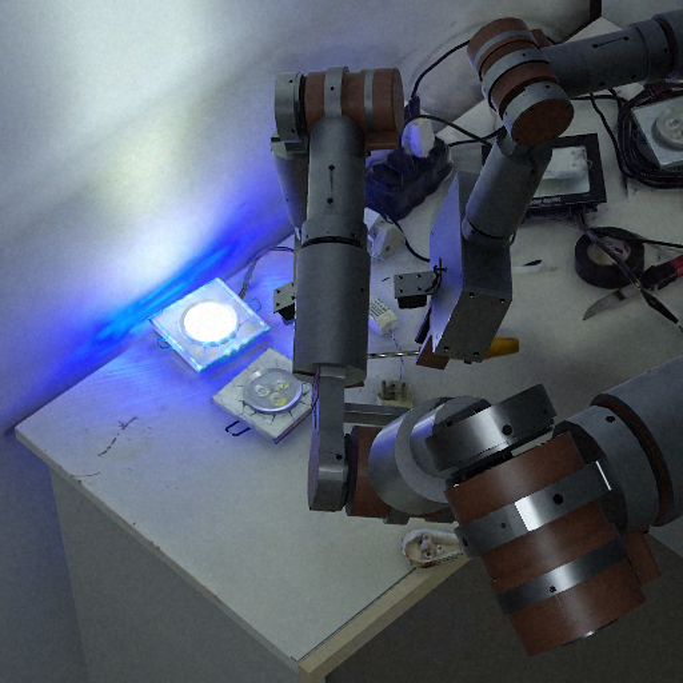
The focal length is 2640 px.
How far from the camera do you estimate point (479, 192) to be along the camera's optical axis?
219.2 cm

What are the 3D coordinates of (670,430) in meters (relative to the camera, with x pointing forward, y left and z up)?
(1.656, -0.206, -0.056)

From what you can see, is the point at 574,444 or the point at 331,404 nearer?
the point at 574,444

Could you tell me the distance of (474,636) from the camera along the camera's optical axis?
316.6 centimetres

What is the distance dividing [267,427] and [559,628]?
0.811 meters

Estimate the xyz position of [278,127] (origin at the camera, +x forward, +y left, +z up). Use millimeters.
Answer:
(2109, 51, 171)

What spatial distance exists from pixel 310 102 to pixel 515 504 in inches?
22.64

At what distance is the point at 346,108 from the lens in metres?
2.096

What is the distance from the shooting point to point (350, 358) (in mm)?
2024

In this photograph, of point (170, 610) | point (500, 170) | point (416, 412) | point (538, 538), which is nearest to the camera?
point (538, 538)

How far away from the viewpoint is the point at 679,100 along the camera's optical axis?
104.92 inches

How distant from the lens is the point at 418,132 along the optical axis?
8.414 ft

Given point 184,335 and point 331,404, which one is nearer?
point 331,404

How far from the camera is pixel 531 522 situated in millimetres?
1618

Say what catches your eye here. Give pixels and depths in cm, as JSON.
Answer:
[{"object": "lit square spotlight", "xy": [195, 326], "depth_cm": 249.0}, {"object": "white driver box", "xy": [384, 322], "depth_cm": 248.6}, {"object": "unlit square spotlight", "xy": [282, 410], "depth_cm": 241.1}, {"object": "black tape roll", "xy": [584, 244], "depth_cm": 253.8}]

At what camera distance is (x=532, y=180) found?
216.5 cm

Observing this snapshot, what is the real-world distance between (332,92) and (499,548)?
57.0cm

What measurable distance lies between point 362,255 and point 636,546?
463mm
